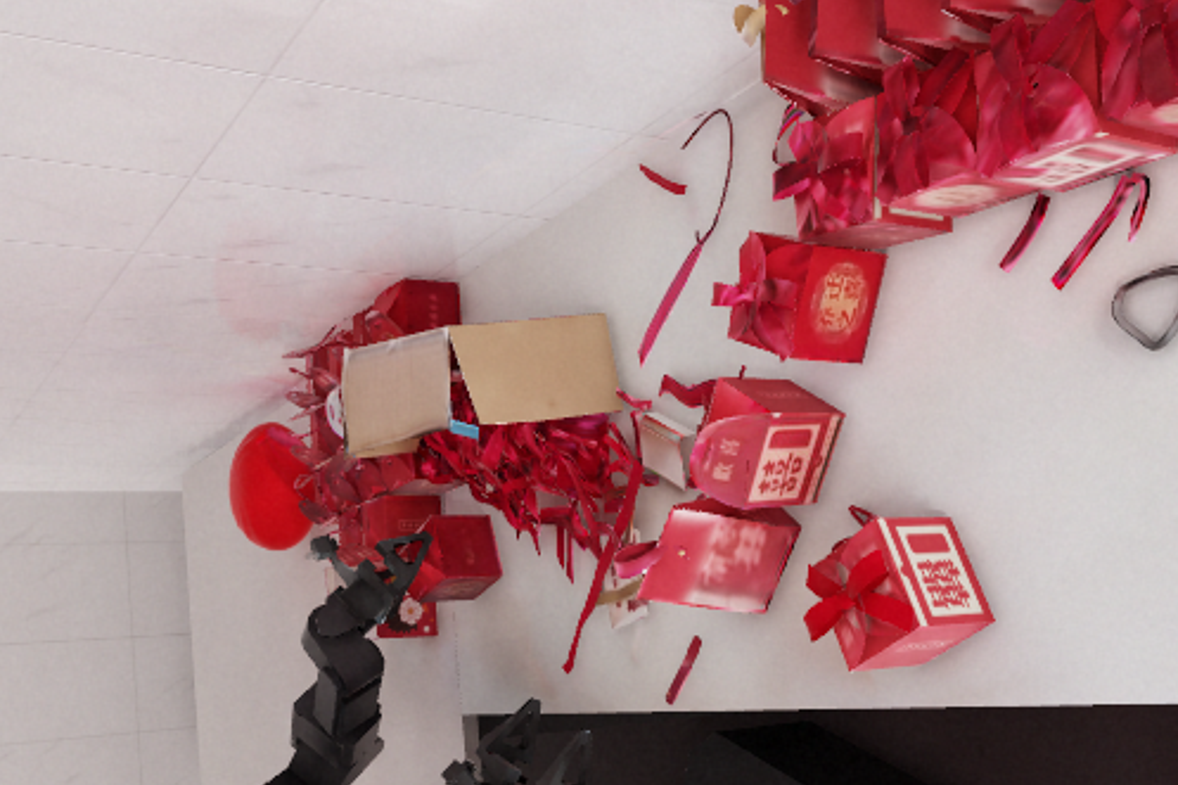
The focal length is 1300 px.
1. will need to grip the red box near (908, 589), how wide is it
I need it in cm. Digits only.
14.3
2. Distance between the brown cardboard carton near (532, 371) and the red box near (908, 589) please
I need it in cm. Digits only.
57.9
